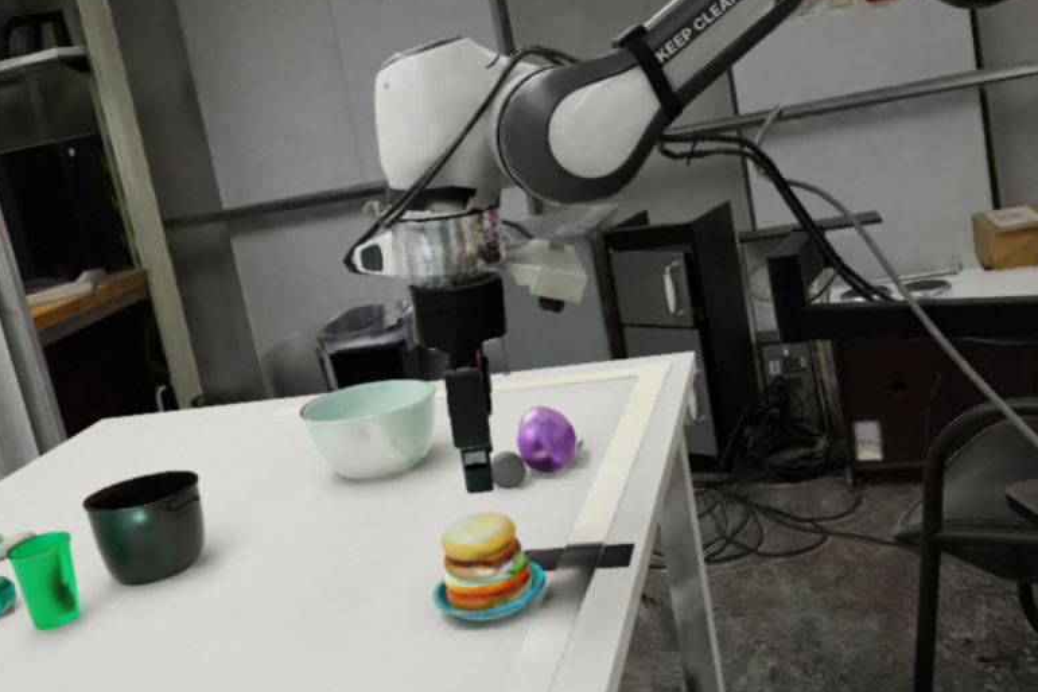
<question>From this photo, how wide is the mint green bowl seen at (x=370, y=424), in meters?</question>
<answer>~0.14 m</answer>
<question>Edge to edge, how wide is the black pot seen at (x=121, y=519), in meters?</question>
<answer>~0.11 m</answer>
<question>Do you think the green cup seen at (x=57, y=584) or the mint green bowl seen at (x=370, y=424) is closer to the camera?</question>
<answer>The green cup</answer>
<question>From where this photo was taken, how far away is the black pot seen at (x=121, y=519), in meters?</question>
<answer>~1.16 m</answer>
